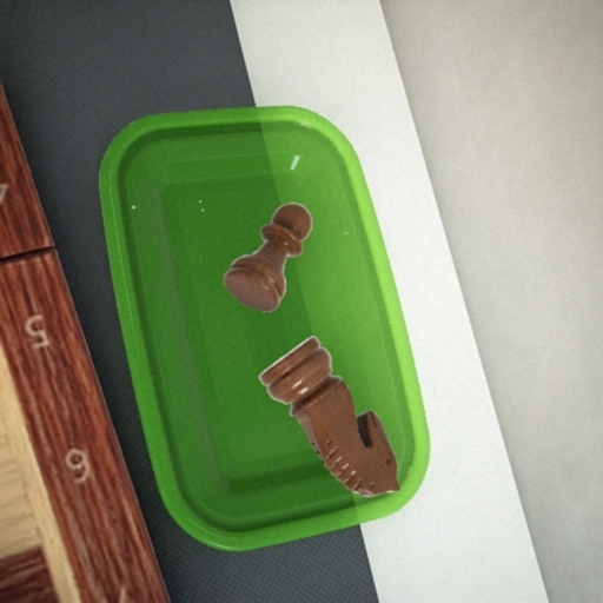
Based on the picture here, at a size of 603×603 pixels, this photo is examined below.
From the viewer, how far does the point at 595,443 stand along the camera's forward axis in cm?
24.4

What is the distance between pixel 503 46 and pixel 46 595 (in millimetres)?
169

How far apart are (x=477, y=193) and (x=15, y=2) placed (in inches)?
5.26

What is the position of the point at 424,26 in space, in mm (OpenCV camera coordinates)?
(35, -79, 288)

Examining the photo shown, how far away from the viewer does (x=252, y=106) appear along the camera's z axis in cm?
28.2

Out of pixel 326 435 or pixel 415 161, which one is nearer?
pixel 326 435

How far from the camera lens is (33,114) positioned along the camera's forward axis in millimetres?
260

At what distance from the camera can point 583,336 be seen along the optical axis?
0.794ft

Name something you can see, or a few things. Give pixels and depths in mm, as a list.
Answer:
- brown pawn [266, 287]: 248 mm
- brown knight [324, 416]: 245 mm

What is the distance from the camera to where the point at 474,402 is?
281 millimetres

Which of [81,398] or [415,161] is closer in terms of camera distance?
[81,398]

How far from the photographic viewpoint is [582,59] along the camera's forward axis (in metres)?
0.23

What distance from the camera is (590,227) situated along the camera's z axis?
0.23 m

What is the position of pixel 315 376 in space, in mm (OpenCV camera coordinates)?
(3, 18, 243)

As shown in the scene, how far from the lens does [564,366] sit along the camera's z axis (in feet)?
0.82

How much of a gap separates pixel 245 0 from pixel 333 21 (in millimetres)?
27

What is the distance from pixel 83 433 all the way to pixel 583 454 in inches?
4.78

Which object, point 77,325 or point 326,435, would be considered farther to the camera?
point 326,435
